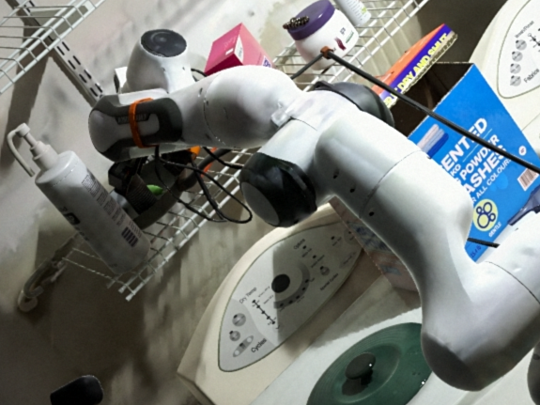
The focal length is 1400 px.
[INFO] the white cylindrical container at (347, 7) or the dark green pot lid at (347, 404) farther away: white cylindrical container
[INFO] camera-to-white pump bottle at (101, 226) distance (m): 2.24
[INFO] farther one between the spot at (226, 115) and the spot at (12, 238): spot at (12, 238)
[INFO] lens-to-spot at (289, 275) distance (m): 2.40
[INFO] depth reading for the spot at (231, 317) (m): 2.38
[INFO] camera-to-spot at (208, 402) distance (m): 2.37
[INFO] the spot at (514, 147) camera distance (m): 2.29
